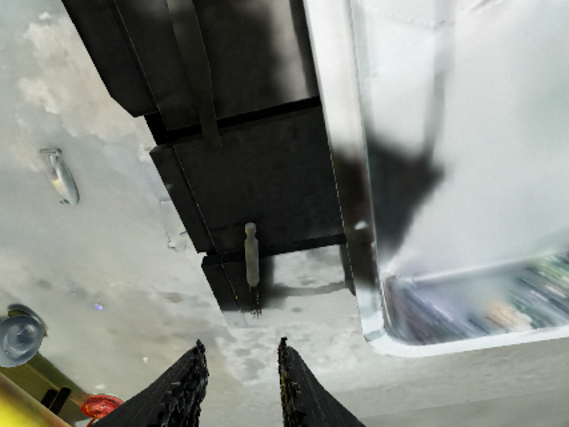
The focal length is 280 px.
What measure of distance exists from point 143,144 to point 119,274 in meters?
0.321

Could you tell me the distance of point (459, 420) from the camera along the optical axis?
42.25 inches

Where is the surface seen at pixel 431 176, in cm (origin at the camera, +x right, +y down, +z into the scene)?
(7.8, -2.0, 16.0)

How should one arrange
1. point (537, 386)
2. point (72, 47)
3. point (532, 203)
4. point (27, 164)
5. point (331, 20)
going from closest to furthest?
point (331, 20)
point (532, 203)
point (72, 47)
point (27, 164)
point (537, 386)

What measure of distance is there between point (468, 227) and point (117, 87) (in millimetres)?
207

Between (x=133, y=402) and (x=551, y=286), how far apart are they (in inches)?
9.03

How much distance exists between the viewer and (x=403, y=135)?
146 millimetres

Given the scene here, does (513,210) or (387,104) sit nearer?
(387,104)

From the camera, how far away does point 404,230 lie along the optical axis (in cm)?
17.9

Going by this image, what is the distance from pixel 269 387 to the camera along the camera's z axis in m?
0.900

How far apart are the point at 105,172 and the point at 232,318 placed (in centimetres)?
39.8

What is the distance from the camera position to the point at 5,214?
504mm

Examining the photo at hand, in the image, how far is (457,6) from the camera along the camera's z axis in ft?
0.388

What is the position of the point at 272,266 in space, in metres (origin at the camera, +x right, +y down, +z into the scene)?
(-0.009, 0.036, 0.195)

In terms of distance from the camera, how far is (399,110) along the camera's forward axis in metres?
0.139

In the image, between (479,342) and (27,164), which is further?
(27,164)

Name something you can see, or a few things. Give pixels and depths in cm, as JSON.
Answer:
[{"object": "thin grey strip", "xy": [199, 83], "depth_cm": 12.7}, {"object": "blue-grey wheel", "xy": [24, 338], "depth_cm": 62.5}]

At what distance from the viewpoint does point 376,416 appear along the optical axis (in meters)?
1.037
